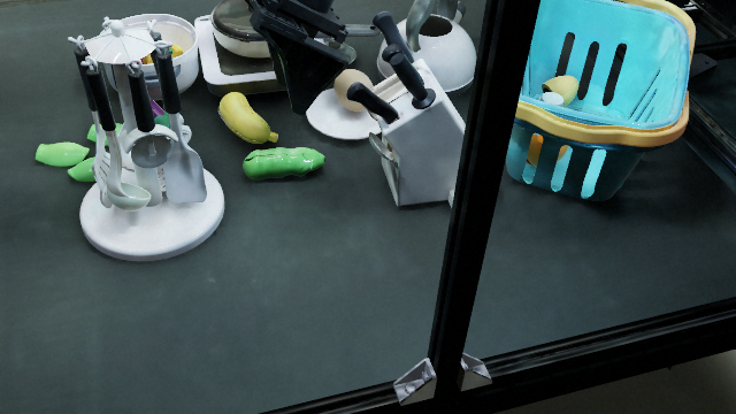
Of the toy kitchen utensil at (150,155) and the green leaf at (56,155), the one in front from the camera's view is the toy kitchen utensil.
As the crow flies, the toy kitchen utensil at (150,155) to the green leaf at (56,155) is 18.7 cm.
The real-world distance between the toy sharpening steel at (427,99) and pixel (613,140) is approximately 17.2 cm.
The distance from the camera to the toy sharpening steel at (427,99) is 68.3 cm.
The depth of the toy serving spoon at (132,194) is 71.8 cm.
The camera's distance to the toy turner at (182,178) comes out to 71.9 cm.
